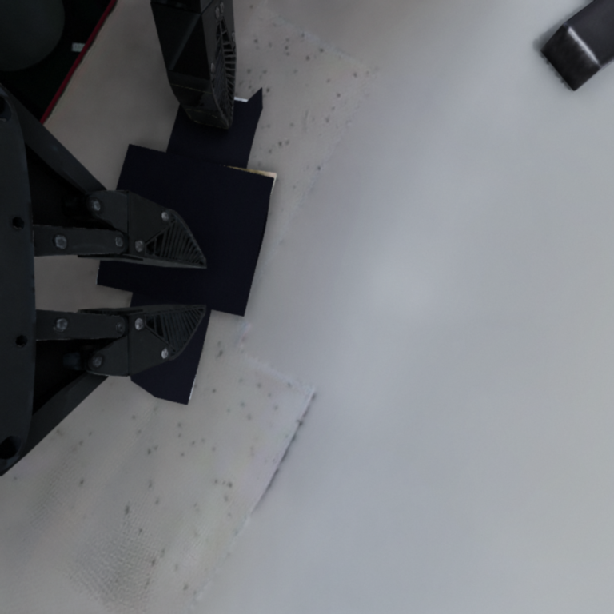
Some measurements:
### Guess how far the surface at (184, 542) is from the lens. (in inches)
8.5 in.

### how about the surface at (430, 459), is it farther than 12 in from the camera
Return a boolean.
False

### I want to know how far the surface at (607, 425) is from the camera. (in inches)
8.9 in.

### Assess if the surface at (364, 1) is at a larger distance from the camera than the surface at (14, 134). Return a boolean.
True

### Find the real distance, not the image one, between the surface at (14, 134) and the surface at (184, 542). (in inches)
9.8 in.

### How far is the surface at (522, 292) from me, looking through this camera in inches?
9.1 in.

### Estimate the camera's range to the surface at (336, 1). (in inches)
9.4 in.

